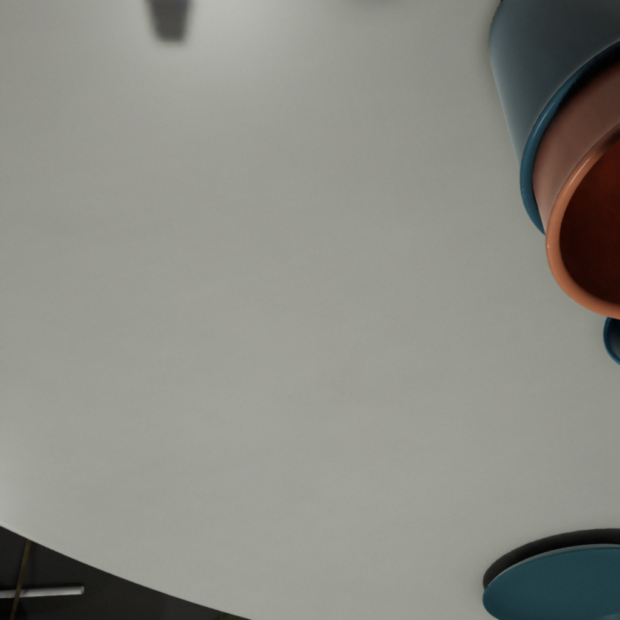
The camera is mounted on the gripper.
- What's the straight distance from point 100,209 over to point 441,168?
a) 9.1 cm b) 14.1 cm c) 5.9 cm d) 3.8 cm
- a
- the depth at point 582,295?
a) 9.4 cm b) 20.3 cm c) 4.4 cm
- a
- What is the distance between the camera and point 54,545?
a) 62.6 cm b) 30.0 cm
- b
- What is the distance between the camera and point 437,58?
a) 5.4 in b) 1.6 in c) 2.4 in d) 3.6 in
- a
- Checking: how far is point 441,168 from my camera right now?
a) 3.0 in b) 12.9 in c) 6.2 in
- c
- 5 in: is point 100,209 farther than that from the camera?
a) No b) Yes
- b
